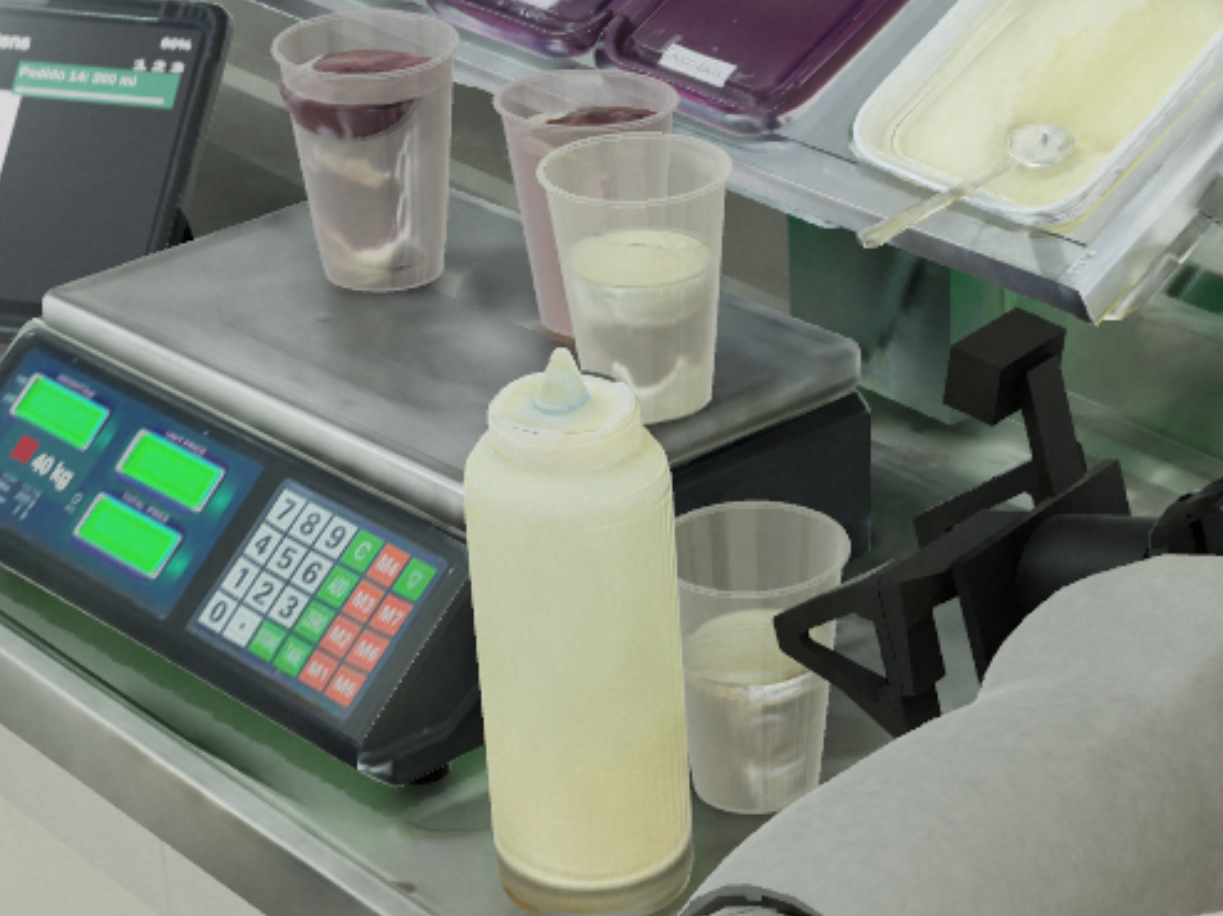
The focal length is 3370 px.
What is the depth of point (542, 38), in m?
1.577
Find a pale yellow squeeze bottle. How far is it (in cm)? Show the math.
Position in the image: (547, 641)
Edge pixels: (481, 682), (682, 670)
Apparent size = sqrt((682 - 481)**2 + (682 - 670)**2) = 201 px
Actual size ~ 7.5 cm
Depth = focal length * actual size / apparent size = 3370 * 7.5 / 201 = 125.7 cm
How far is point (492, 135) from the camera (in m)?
2.008
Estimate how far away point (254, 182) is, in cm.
200.4
